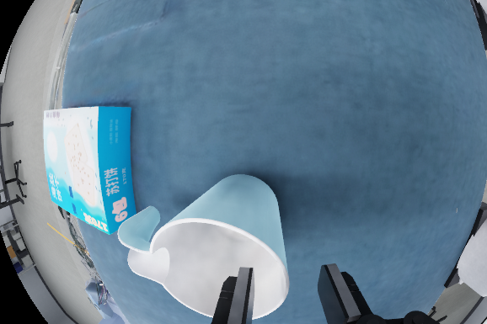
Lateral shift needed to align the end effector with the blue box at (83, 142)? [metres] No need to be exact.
About 0.20 m to the left, I think.
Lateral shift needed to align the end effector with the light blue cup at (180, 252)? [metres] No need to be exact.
About 0.07 m to the left, I think.
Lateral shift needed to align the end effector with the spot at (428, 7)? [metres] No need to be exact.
About 0.20 m to the right, I think.
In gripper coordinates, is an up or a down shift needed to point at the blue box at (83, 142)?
It's up in the gripper's frame.
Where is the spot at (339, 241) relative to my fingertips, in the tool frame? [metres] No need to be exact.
It's 0.07 m to the right, 0.04 m down and 0.10 m forward in the gripper's frame.
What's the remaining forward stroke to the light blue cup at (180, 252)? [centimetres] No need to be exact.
Estimated 3 cm.
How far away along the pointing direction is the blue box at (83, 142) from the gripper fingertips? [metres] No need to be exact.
Roughly 0.06 m.
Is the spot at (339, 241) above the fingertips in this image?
Yes.
